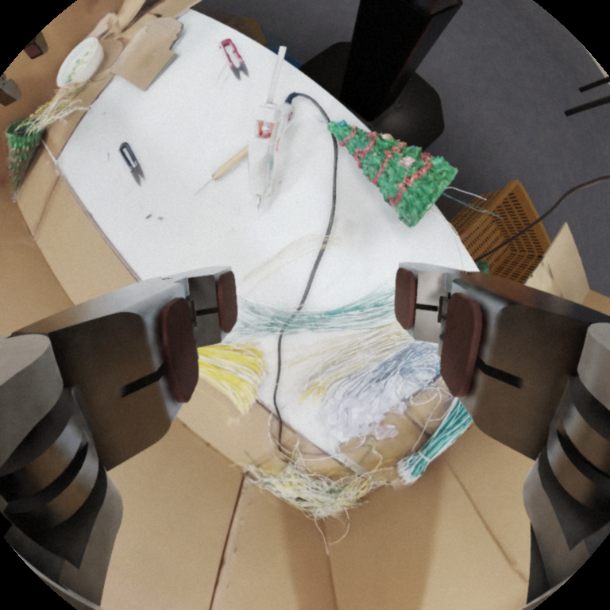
Measured from the camera, the white hot glue gun located at <260, 140> is 24.0 centimetres away.
The brown cardboard sheet located at <146, 67> sits 26.6 centimetres from the camera.
The depth of the point at <283, 366> exceeds that of the green tree figurine located at <380, 160> by 13.7 centimetres.
The distance between the lens and the awl located at <233, 164> is 31.9 centimetres.
The distance from the camera to the point at <442, 280> is 10.4 centimetres.
The brown cardboard sheet located at <146, 67> and the awl located at <233, 164> are 29.7 centimetres apart.
